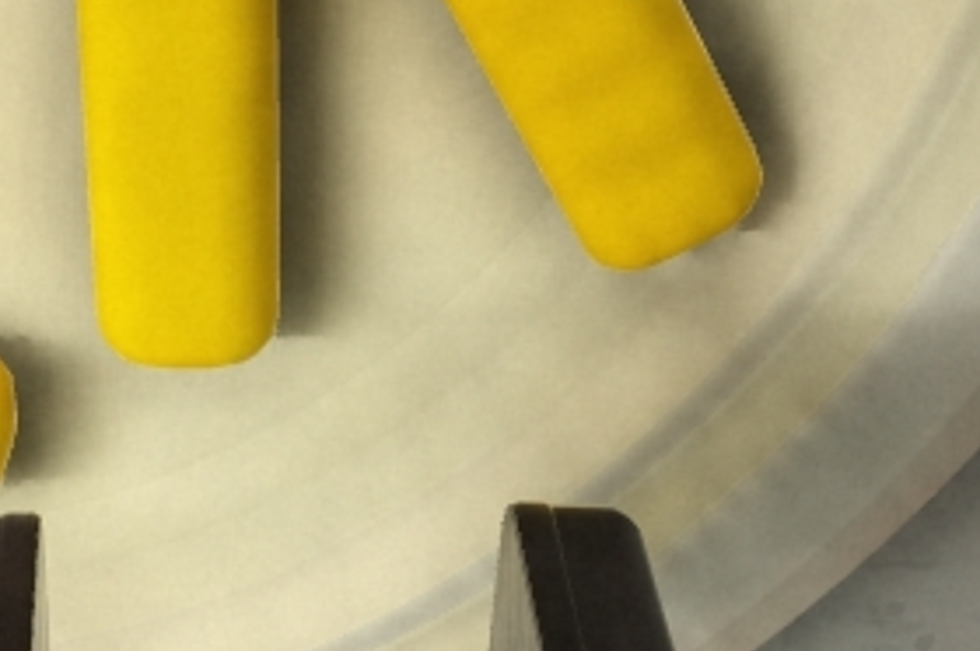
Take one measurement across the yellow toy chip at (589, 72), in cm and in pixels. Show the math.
Physical size ≈ 1.2 cm
Edge pixels: (511, 116), (688, 17)
Size in pixels = √((688 − 511)² + (116 − 17)²) = 203 px
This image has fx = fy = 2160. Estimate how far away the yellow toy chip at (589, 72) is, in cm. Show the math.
Depth = focal length × physical size / size in pixels = 2160 × 1.2 / 203 = 12.8 cm
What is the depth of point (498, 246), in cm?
15.1
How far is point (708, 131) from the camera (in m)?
0.14
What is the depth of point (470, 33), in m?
0.13
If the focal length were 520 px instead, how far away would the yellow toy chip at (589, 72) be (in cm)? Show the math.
Depth = focal length × physical size / size in pixels = 520 × 1.2 / 203 = 3.1 cm
